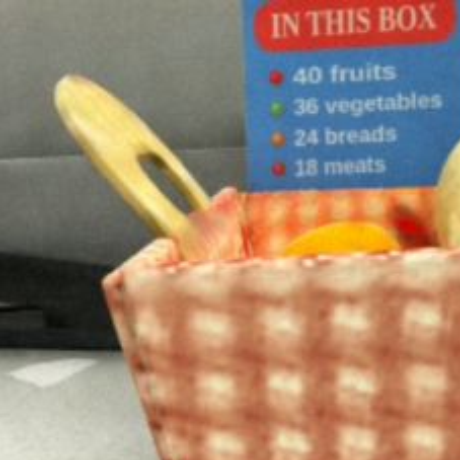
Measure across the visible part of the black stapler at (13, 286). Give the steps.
Physical size ≈ 5.5 cm
Edges: (12, 348), (14, 249)
Apparent size = √((14 - 12)² + (348 - 249)²) = 99 px
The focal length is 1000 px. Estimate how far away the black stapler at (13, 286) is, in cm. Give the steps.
Depth = focal length × physical size / apparent size = 1000 × 5.5 / 99 = 55.6 cm
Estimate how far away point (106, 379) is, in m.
0.49
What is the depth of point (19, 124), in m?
0.60
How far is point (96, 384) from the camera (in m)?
0.48
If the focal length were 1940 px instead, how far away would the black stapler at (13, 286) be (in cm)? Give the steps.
Depth = focal length × physical size / apparent size = 1940 × 5.5 / 99 = 107.8 cm
